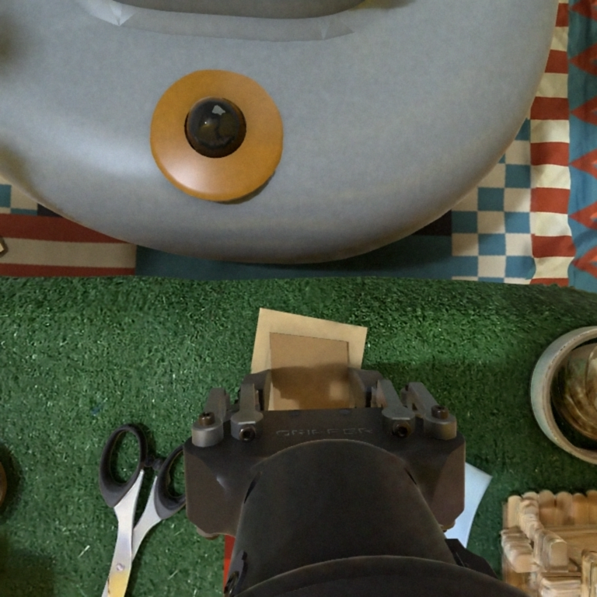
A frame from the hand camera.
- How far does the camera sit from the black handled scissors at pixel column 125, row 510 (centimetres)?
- 22.2 centimetres
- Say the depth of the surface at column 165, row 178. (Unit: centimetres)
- 25.6 centimetres
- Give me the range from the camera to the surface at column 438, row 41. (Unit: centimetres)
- 25.6 centimetres
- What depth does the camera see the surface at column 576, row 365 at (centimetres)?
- 21.8 centimetres
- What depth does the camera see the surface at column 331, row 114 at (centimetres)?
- 25.4 centimetres
